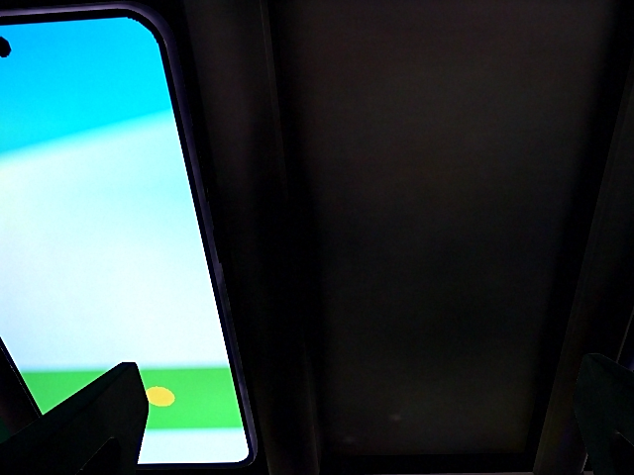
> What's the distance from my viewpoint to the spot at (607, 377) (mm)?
approximately 93 millimetres
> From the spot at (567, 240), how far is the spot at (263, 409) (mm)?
approximately 112 millimetres
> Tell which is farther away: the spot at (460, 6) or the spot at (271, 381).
the spot at (271, 381)
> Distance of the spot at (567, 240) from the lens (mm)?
approximately 149 millimetres
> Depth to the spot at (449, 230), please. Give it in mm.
approximately 148 millimetres
